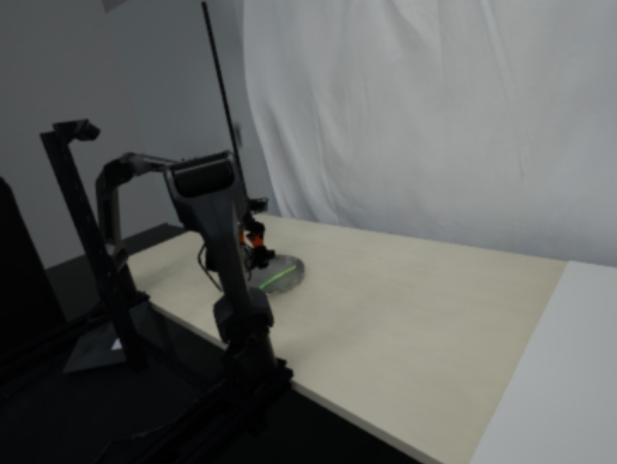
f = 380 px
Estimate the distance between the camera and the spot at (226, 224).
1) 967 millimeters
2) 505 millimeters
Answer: 2
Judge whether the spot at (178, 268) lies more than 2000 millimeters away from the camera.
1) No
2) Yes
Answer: 1
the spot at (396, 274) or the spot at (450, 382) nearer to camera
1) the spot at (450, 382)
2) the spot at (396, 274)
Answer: 1
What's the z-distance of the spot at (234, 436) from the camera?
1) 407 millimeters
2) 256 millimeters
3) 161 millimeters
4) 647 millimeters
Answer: 4
